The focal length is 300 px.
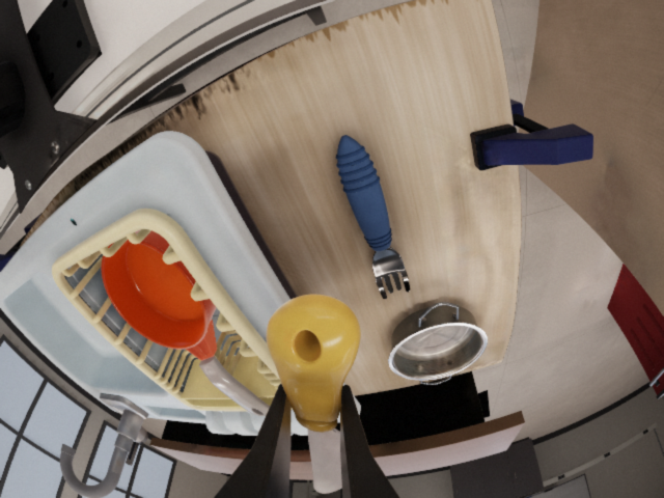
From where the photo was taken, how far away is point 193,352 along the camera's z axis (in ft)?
0.62

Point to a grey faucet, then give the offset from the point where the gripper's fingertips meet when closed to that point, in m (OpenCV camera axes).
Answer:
(135, 435), offset (-0.243, 0.184, 0.168)

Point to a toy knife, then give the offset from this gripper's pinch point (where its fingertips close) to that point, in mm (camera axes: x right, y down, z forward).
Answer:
(324, 347), offset (3, -27, -26)

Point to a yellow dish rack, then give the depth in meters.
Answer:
[201,395], 0.217 meters

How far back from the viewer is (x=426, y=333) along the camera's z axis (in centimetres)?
28.9

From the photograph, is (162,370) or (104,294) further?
(162,370)

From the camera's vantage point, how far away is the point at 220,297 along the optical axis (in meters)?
0.14

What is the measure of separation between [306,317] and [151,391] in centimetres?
29.1

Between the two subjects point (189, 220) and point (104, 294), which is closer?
point (189, 220)

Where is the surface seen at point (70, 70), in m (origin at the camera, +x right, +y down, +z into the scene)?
(-0.186, -0.127, 0.123)

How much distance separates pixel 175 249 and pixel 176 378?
166 millimetres

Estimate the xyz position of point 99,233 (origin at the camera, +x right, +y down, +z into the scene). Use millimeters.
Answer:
(-118, -8, 117)

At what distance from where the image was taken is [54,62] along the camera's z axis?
4.59 inches

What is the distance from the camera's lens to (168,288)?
0.20m

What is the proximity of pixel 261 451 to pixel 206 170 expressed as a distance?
0.10 meters

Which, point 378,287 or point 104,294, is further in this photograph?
point 378,287

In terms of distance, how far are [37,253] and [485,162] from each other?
1.034ft

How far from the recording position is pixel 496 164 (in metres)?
0.17

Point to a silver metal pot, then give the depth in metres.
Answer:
[435, 352], 0.310 metres

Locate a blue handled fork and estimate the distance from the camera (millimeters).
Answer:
[376, 218], 191 millimeters

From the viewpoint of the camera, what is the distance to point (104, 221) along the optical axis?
120 millimetres

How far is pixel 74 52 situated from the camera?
0.381ft
